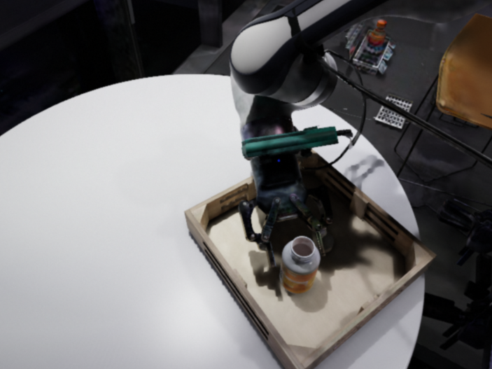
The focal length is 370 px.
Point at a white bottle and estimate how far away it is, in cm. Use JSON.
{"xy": [293, 256], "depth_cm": 51.9}
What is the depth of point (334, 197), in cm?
70.9
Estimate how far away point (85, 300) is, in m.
0.558
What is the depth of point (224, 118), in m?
0.874
